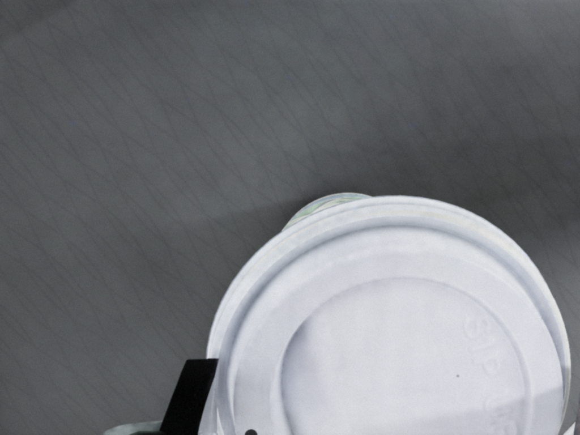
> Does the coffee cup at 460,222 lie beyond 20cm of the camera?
no
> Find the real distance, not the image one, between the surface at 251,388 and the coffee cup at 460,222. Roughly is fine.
6cm
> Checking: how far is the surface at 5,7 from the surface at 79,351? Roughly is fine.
14cm
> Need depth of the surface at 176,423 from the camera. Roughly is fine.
12cm
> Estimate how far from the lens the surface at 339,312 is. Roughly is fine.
15cm
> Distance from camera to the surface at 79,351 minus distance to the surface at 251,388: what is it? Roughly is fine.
13cm
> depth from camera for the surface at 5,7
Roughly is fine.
25cm
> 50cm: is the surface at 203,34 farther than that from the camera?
no
